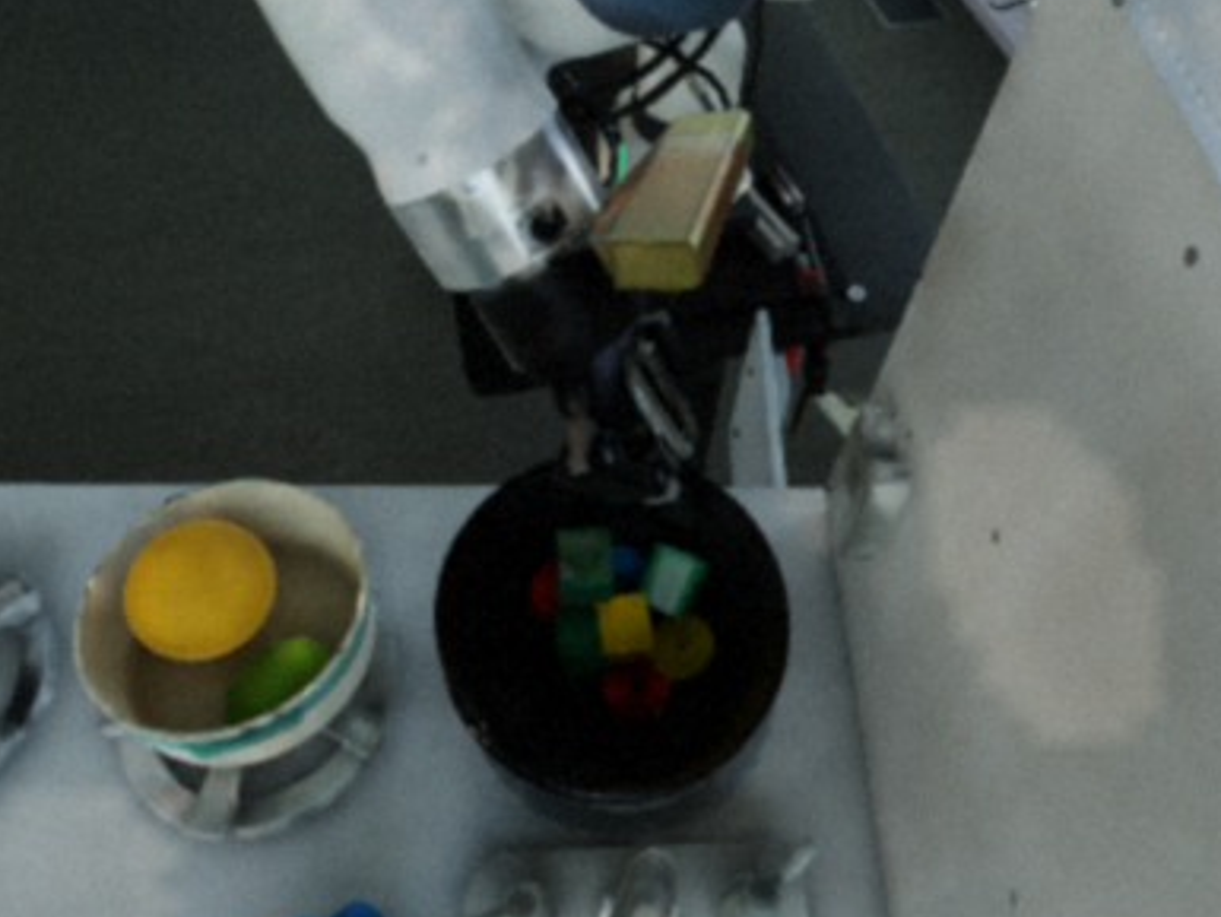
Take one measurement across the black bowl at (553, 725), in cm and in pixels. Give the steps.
Actual span: about 17.1 cm
Opposite edges: (435, 626), (789, 626)
Apparent span = 789 - 435 = 354 px
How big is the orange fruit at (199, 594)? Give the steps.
Actual span: about 6.3 cm
Opposite edges: (199, 520), (199, 659)
Apparent span = 659 - 520 = 139 px
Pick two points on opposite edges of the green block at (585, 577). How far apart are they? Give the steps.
Actual span: about 3.9 cm
Opposite edges: (582, 529), (587, 605)
Apparent span = sqrt((587 - 582)^2 + (605 - 529)^2) = 76 px
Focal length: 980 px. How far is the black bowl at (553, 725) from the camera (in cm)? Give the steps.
Depth = focal length * actual span / apparent span = 980 * 17.1 / 354 = 47.3 cm
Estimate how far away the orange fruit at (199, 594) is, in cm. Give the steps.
Depth = focal length * actual span / apparent span = 980 * 6.3 / 139 = 44.4 cm
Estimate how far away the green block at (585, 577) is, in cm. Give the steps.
Depth = focal length * actual span / apparent span = 980 * 3.9 / 76 = 50.3 cm
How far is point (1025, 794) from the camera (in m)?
0.333
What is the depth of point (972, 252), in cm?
38.9
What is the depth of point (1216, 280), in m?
0.240
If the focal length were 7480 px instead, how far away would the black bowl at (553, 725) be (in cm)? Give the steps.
Depth = focal length * actual span / apparent span = 7480 * 17.1 / 354 = 361.3 cm
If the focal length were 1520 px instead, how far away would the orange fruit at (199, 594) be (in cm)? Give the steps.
Depth = focal length * actual span / apparent span = 1520 * 6.3 / 139 = 68.9 cm
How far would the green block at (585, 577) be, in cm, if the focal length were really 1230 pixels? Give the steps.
Depth = focal length * actual span / apparent span = 1230 * 3.9 / 76 = 63.1 cm
